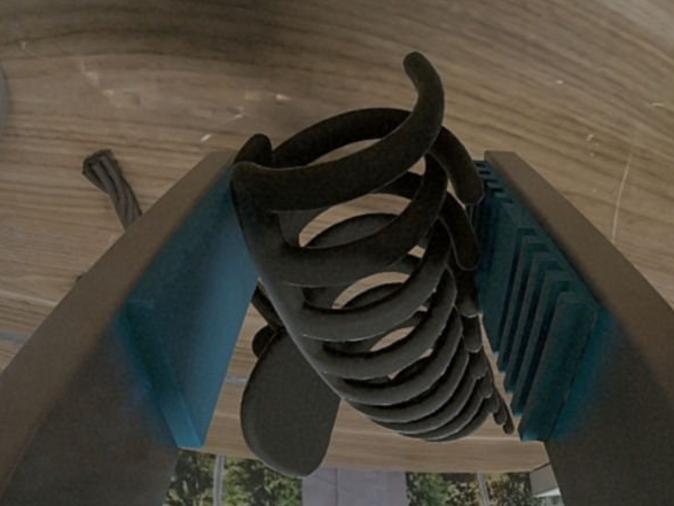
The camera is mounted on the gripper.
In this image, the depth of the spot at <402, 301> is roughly 7cm.
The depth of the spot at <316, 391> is 10cm.
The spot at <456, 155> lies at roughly 6cm from the camera.
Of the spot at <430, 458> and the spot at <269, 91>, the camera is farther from the spot at <430, 458>.
